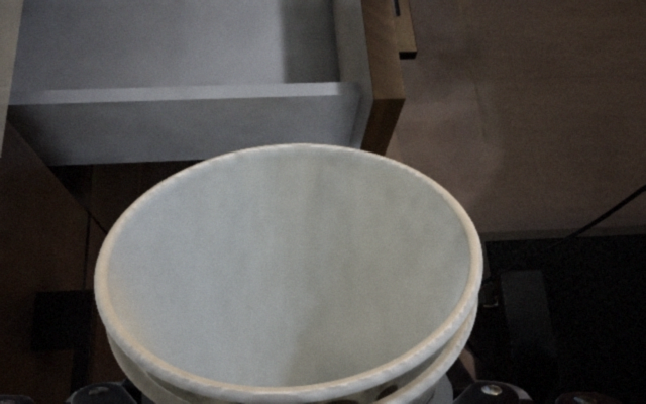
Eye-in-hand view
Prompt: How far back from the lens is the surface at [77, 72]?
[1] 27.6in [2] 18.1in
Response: [2]

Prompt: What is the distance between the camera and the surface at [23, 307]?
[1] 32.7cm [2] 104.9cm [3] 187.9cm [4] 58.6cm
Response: [1]

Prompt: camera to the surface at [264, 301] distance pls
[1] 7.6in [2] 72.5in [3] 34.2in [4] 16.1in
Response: [1]

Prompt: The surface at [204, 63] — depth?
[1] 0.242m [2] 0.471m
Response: [2]

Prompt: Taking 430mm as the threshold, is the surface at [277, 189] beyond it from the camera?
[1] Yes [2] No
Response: [2]

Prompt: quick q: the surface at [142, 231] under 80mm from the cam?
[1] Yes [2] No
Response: [2]

